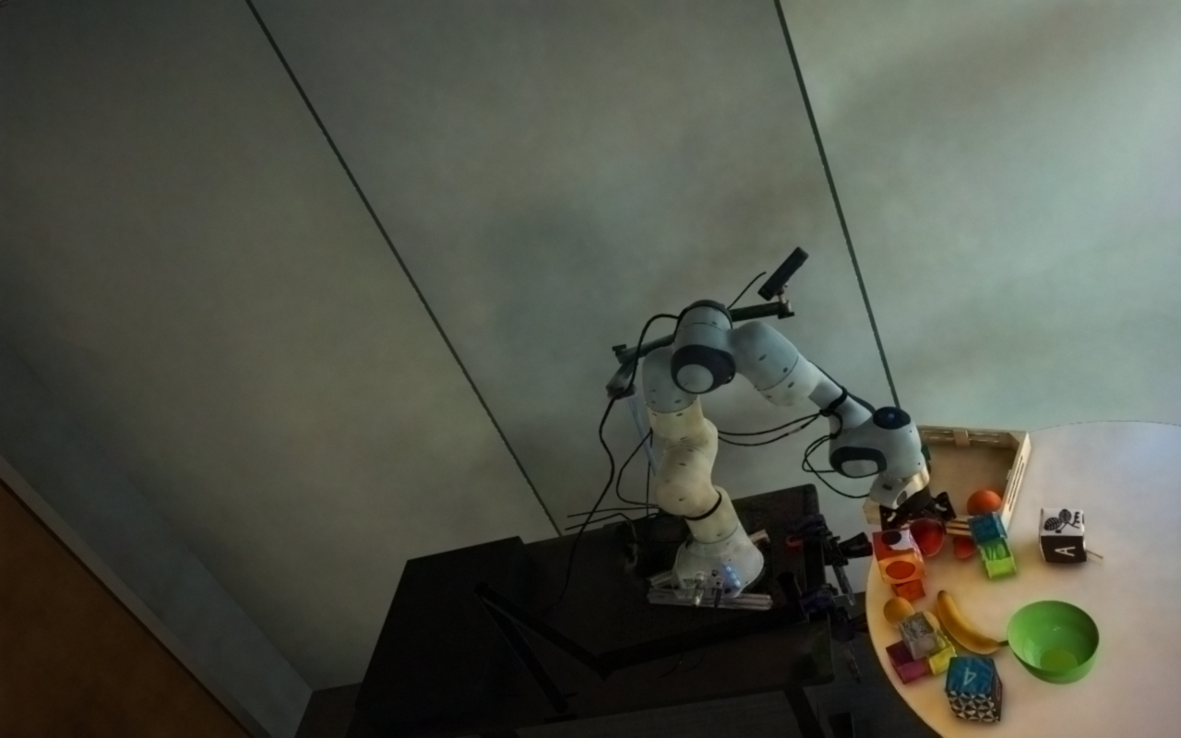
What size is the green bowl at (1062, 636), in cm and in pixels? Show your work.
True size ~ 15.4 cm
Edges: (1039, 678), (1065, 602)
Apparent size = sqrt((1065 - 1039)**2 + (678 - 602)**2) = 80 px
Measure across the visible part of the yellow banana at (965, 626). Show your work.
True size ~ 14.6 cm
Edges: (937, 604), (994, 650)
Apparent size = sqrt((994 - 937)**2 + (650 - 604)**2) = 73 px
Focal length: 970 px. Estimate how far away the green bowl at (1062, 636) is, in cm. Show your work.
Distance = focal length * true size / apparent size = 970 * 15.4 / 80 = 186.7 cm
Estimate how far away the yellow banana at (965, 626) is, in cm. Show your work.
Distance = focal length * true size / apparent size = 970 * 14.6 / 73 = 194.0 cm
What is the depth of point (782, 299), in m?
2.297
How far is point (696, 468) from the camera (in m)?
2.035
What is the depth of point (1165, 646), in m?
1.733
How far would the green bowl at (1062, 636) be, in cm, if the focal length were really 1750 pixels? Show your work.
Distance = focal length * true size / apparent size = 1750 * 15.4 / 80 = 336.9 cm
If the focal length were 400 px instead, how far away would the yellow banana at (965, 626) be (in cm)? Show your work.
Distance = focal length * true size / apparent size = 400 * 14.6 / 73 = 80.0 cm
